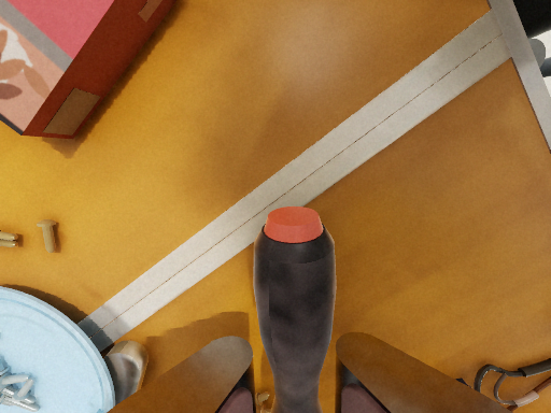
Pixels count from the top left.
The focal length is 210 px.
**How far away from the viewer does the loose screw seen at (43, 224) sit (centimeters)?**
10.5

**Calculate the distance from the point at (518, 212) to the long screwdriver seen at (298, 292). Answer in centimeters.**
13.9

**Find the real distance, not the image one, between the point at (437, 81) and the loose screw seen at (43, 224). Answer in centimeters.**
20.1

